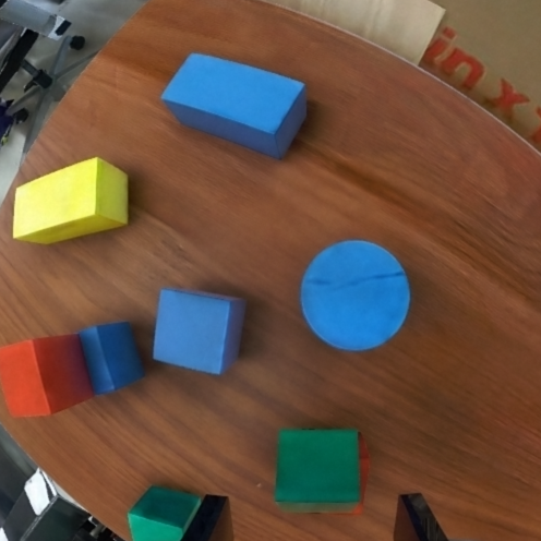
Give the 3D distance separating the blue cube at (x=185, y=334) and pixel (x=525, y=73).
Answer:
About 21.3 cm.
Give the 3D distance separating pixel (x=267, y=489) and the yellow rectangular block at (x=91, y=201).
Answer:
About 16.1 cm.
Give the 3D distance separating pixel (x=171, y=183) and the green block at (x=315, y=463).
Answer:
About 14.1 cm.
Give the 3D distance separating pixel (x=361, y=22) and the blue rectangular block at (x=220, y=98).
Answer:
About 11.4 cm.
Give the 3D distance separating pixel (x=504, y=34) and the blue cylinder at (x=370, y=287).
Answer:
About 16.0 cm.
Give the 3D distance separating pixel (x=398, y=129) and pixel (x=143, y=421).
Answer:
About 19.8 cm.
